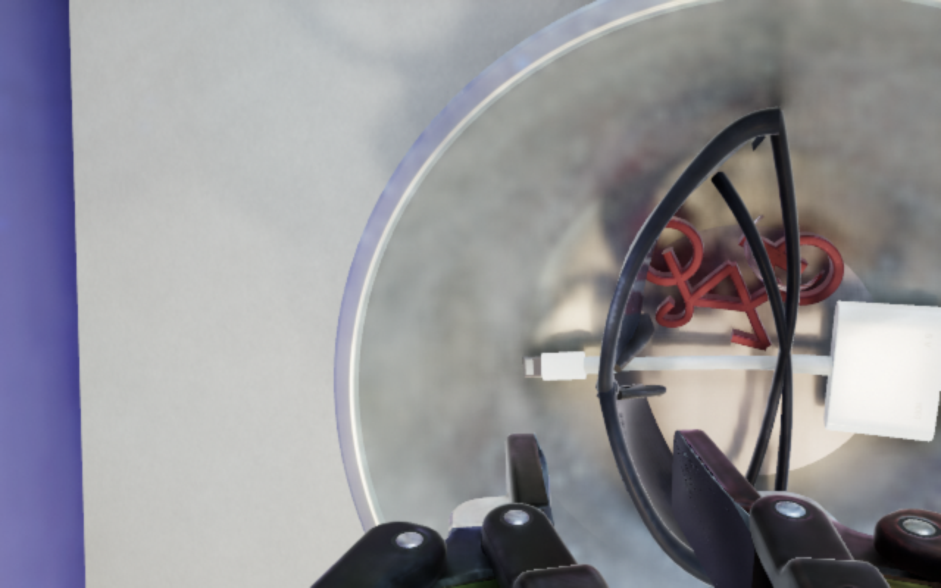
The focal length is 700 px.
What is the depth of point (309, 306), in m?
0.27
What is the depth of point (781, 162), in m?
0.17
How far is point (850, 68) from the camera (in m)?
0.16
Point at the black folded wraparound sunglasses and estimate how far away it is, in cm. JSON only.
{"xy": [624, 410], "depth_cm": 21.1}
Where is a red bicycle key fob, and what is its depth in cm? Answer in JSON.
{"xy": [724, 302], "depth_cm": 20.9}
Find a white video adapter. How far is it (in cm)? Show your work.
Location: (878, 362)
Edges: (862, 433), (870, 303)
Span in the image = √((870 - 862)² + (433 - 303)²) = 130 px
Actual span ≈ 3.7 cm
Distance = focal length × actual span / span in the image = 700 × 3.7 / 130 = 19.9 cm
